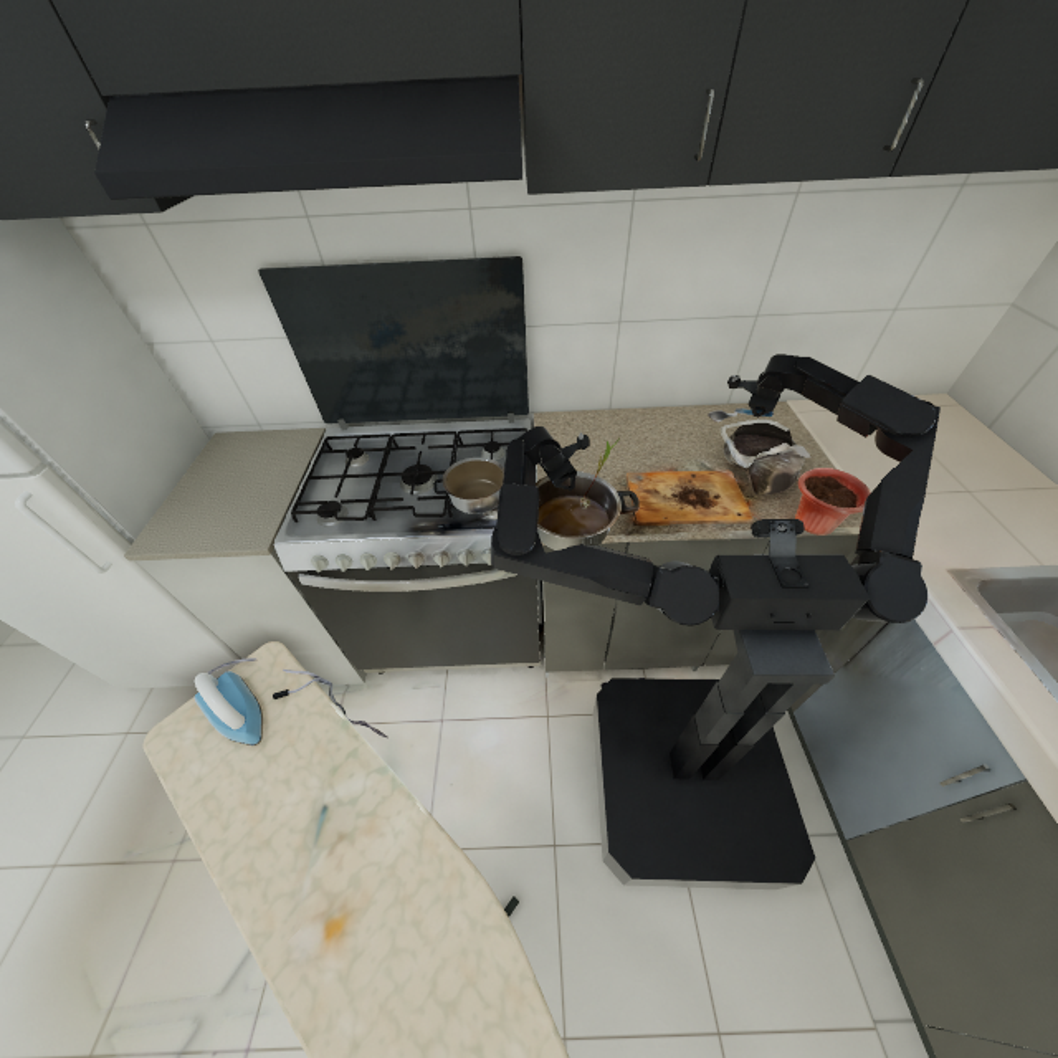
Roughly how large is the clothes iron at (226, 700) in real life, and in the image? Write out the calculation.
True size ≈ 20.6 cm
Edges: (206, 673), (257, 744)
Size in the image = √((257 - 206)² + (744 - 673)²) = 87 px
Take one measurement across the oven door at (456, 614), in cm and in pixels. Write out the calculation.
True size ≈ 74.8 cm
Edges: (322, 620), (536, 611)
Size in the image = √((536 - 322)² + (620 - 611)²) = 214 px
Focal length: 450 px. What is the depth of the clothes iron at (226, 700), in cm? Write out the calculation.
Distance = focal length × true size / size in the image = 450 × 20.6 / 87 = 106.6 cm
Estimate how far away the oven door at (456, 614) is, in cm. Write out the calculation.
Distance = focal length × true size / size in the image = 450 × 74.8 / 214 = 157.3 cm
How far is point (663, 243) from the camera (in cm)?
128.0
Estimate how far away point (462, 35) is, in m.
0.784
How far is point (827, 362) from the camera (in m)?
1.561
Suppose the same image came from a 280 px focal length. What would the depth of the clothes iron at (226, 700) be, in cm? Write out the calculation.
Distance = focal length × true size / size in the image = 280 × 20.6 / 87 = 66.3 cm
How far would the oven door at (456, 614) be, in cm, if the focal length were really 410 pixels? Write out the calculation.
Distance = focal length × true size / size in the image = 410 × 74.8 / 214 = 143.3 cm
